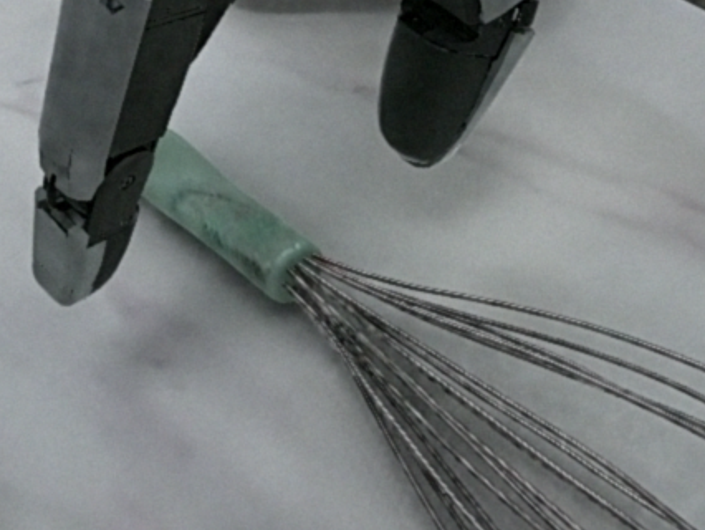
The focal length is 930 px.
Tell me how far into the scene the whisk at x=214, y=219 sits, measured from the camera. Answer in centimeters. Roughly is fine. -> approximately 27 cm
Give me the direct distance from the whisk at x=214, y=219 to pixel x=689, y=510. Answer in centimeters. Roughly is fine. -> approximately 14 cm
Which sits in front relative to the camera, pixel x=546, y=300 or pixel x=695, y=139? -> pixel x=546, y=300
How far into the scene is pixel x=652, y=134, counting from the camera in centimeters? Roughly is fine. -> approximately 34 cm
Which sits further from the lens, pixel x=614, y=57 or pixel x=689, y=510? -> pixel x=614, y=57
